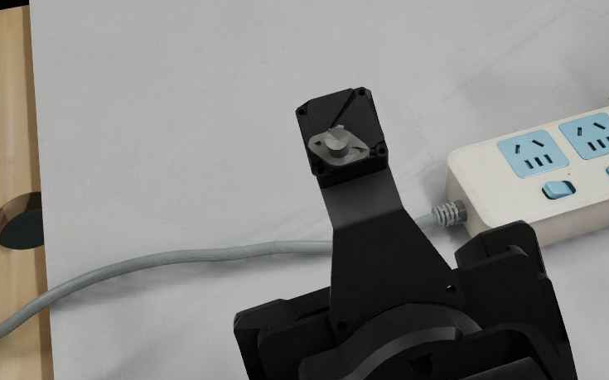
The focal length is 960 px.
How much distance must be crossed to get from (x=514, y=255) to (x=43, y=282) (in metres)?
0.347

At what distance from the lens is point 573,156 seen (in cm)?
56.3

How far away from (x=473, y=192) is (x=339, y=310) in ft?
0.781

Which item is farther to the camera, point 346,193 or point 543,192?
point 543,192

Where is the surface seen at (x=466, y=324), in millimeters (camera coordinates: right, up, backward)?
(55, -45, -321)

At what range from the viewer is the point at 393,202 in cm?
32.4

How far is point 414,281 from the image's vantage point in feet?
1.081

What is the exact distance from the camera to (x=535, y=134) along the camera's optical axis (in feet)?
1.896

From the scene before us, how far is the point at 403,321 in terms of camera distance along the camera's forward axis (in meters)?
0.298

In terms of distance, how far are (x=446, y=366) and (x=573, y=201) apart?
27.9 centimetres

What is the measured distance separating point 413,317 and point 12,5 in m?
1.430

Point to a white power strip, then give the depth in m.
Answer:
(484, 185), 0.552 m

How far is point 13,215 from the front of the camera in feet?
2.128

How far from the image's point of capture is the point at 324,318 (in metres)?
0.334

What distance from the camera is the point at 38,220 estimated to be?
1.482 m

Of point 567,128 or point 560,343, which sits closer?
point 560,343

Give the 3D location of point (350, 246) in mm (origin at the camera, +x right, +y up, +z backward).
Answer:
(16, -19, -326)

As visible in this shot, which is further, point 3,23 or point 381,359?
point 3,23
